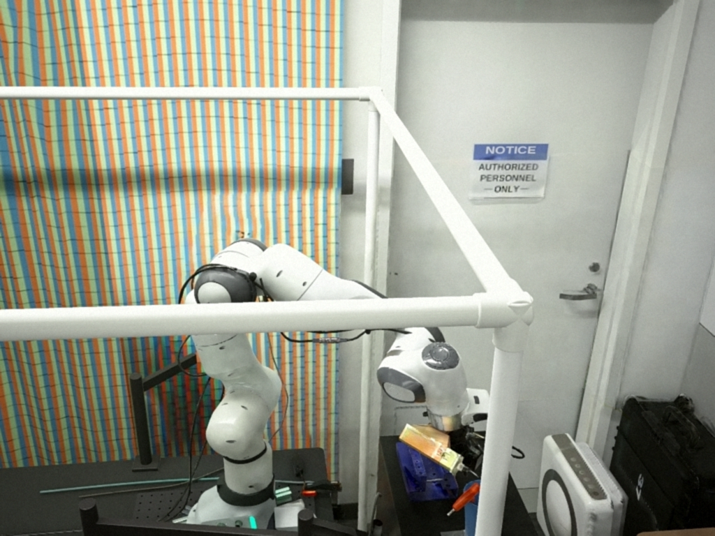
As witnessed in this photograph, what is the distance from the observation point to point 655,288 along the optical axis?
2.65m

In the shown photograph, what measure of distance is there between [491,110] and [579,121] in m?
0.32

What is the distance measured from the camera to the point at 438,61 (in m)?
2.34

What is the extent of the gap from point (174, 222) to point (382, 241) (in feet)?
2.30

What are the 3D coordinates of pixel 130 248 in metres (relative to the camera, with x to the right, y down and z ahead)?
(-0.746, -0.063, 2.312)

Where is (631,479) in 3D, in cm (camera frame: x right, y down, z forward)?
(107.4, 82.8, 275.4)

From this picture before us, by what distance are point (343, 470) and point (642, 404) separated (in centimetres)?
122.1

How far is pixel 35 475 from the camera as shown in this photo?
1903mm

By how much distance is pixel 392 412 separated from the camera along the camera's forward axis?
291.0cm

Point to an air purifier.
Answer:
[574,509]

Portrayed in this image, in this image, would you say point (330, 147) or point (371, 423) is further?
point (371, 423)

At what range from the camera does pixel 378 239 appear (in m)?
2.43

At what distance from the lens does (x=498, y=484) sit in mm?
884

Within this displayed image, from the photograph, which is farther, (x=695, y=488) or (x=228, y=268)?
(x=695, y=488)

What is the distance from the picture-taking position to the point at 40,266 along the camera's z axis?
2.31 meters

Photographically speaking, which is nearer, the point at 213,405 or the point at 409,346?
the point at 409,346

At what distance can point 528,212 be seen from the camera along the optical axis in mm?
2602

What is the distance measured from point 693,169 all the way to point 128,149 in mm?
1908
